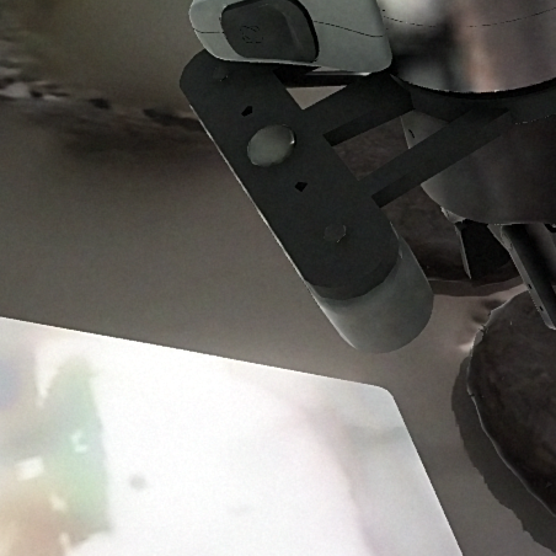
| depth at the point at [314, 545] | 17.0in |
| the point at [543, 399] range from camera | 19.2in |
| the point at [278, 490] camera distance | 17.8in |
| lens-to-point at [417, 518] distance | 17.6in |
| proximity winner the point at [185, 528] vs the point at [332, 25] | the point at [332, 25] |
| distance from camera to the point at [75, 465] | 18.0in |
